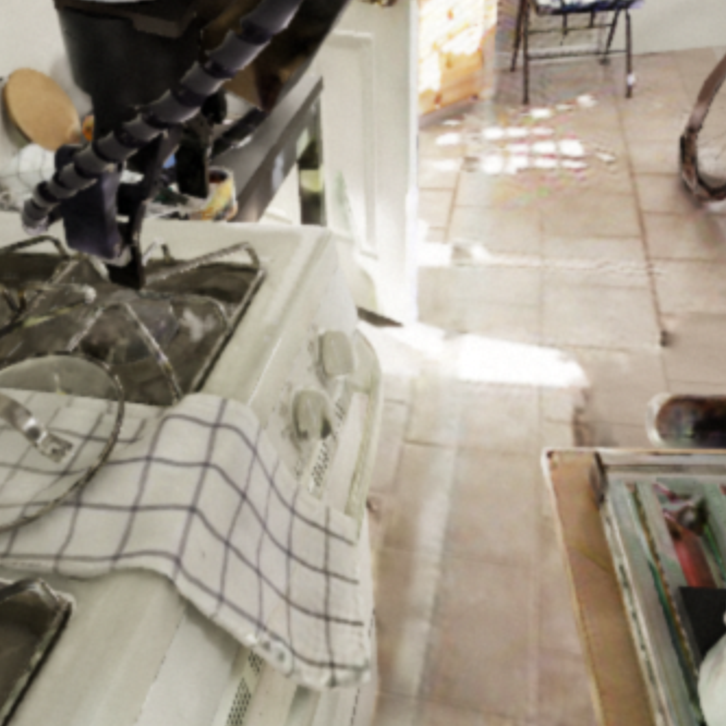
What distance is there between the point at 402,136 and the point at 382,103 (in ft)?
0.300

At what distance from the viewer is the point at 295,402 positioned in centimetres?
66.3

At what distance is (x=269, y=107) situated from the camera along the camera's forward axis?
31.0cm

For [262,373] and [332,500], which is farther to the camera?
[332,500]

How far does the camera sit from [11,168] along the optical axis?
113.5cm

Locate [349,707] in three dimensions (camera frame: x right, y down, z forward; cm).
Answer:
(-2.4, 45.8, 103.3)

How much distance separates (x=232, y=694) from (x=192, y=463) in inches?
6.67

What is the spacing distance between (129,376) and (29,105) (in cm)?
100.1

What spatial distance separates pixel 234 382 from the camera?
58.3 cm

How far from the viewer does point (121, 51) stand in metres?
0.336

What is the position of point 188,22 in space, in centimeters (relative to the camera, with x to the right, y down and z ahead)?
(-8.0, -15.5, 33.3)

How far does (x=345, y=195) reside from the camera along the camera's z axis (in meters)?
2.076

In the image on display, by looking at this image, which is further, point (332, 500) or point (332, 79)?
point (332, 79)

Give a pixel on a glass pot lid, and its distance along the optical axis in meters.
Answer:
[64,404], 0.531 meters

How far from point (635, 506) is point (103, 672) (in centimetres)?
47.4

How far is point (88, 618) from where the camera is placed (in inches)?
16.78

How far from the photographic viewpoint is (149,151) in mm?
390
